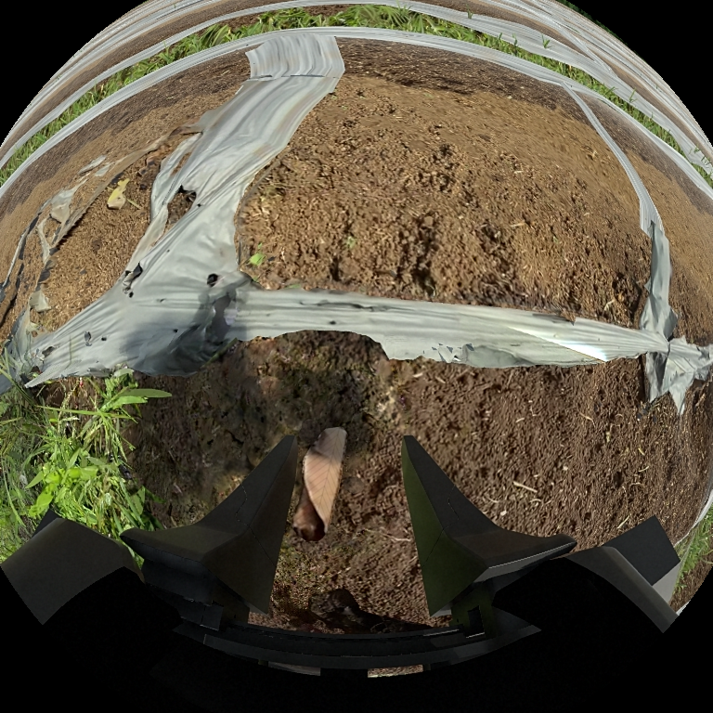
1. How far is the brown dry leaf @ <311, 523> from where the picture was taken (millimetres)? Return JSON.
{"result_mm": 187}
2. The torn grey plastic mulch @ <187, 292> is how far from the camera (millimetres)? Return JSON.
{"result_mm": 184}
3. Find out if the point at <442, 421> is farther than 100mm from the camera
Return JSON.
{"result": true}
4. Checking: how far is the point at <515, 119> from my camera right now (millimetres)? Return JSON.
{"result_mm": 266}
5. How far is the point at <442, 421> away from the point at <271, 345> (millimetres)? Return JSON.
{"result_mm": 143}
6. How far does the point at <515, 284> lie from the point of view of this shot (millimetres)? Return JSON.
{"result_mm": 202}
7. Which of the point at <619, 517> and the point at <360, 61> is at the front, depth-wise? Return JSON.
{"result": "point at <619, 517>"}
